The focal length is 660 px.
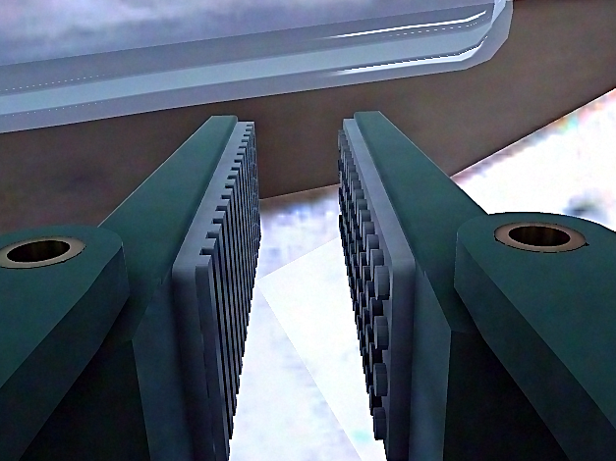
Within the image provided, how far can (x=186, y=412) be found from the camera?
0.060 m

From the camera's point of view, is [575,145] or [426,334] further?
[575,145]

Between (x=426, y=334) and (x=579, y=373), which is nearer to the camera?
(x=579, y=373)

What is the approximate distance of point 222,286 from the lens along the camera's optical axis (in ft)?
0.218

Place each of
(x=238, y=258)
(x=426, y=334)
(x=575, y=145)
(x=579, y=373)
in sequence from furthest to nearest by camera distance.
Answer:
(x=575, y=145) → (x=238, y=258) → (x=426, y=334) → (x=579, y=373)

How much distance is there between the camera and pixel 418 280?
55 mm

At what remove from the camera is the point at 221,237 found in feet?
0.219

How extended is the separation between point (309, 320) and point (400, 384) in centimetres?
9.3

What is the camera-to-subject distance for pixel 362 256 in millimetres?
76

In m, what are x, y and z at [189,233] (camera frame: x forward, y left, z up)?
(0.064, 0.011, 0.000)

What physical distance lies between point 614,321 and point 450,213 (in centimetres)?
3.2

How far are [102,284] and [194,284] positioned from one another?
0.015 meters

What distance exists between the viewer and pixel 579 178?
0.486 ft

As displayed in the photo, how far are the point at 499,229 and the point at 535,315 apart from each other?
0.52 inches

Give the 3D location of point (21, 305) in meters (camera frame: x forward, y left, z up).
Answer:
(0.037, 0.016, -0.004)

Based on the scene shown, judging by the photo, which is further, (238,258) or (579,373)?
(238,258)

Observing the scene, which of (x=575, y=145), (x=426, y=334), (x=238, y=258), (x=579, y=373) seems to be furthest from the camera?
(x=575, y=145)

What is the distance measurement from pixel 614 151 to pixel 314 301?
2.93 inches

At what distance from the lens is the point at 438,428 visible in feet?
0.155

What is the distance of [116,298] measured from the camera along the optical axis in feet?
0.145

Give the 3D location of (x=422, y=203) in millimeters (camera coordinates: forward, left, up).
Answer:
(68, -12, 3)

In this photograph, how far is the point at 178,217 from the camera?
6.6 centimetres
